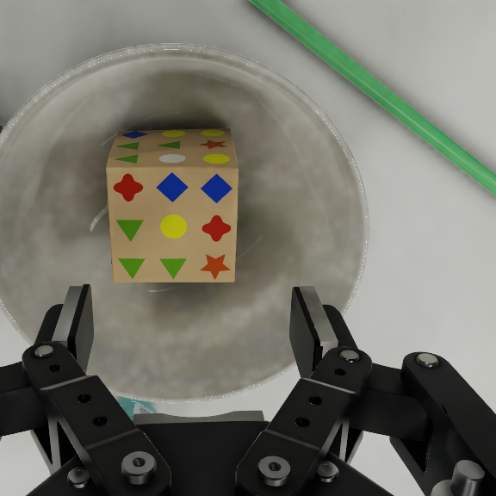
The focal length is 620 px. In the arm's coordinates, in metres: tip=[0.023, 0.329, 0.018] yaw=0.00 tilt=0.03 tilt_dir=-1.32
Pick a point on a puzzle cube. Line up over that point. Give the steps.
Puzzle cube: pixel (158, 220)
Where the gripper would land: (191, 242)
Error right in the image ≈ -0.013 m
Error up in the image ≈ 0.011 m
Image right, in the arm's axes = (cos(yaw), sin(yaw)) = (cos(0.00), sin(0.00)) = (1.000, 0.000)
Image up, in the arm's axes = (-sin(yaw), cos(yaw)) = (0.000, 1.000)
Move = error right × image right + error up × image up = -0.013 × (1.000, 0.000) + 0.011 × (0.000, 1.000) = (-0.013, 0.011) m
New position = tip + move = (0.023, 0.329) + (-0.013, 0.011) = (0.010, 0.340) m
Distance to move = √((-0.013)² + 0.011²) = 0.017 m
Already lined up (within 0.02 m)? 0.017 < 0.02, so yes
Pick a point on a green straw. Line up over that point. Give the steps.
Green straw: pixel (486, 179)
Where the gripper would land: (191, 242)
Error right in the image ≈ 0.149 m
Error up in the image ≈ 0.010 m
Image right, in the arm's axes = (cos(yaw), sin(yaw)) = (cos(0.00), sin(0.00)) = (1.000, 0.000)
Image up, in the arm's axes = (-sin(yaw), cos(yaw)) = (0.000, 1.000)
Move = error right × image right + error up × image up = 0.149 × (1.000, 0.000) + 0.010 × (0.000, 1.000) = (0.149, 0.010) m
New position = tip + move = (0.023, 0.329) + (0.149, 0.010) = (0.172, 0.339) m
Distance to move = √(0.149² + 0.010²) = 0.149 m
Already lined up (within 0.02 m)? 0.149 ≥ 0.02, so no
